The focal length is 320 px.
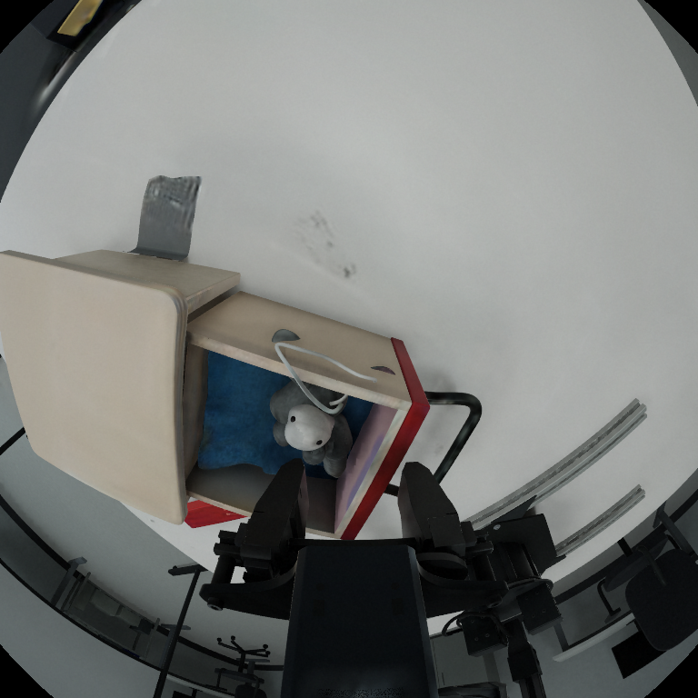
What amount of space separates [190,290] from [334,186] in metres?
0.112

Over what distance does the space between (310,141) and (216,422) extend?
190 millimetres

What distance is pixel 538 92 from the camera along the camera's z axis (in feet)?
0.492

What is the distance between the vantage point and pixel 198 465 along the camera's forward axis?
183 mm

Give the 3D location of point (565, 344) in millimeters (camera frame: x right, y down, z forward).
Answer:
(185, -4, 224)

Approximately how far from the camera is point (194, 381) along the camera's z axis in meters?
0.155

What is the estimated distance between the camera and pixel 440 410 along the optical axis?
0.246 meters

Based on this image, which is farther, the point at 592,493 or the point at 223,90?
the point at 592,493

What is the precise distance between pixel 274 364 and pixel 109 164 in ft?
0.734

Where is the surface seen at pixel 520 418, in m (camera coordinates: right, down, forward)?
(0.155, 0.063, 0.251)

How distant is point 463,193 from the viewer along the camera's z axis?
0.185 metres

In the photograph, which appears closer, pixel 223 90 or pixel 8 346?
pixel 8 346

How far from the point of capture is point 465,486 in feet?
0.921

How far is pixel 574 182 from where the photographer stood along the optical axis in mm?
175

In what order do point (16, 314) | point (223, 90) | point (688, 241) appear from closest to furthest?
point (16, 314) → point (223, 90) → point (688, 241)

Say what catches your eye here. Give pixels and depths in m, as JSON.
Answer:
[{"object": "grey plush toy", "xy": [292, 403], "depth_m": 0.161}, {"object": "wooden cabinet", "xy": [104, 350], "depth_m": 0.115}]

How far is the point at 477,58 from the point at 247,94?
166 mm

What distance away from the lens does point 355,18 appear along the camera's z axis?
135 millimetres
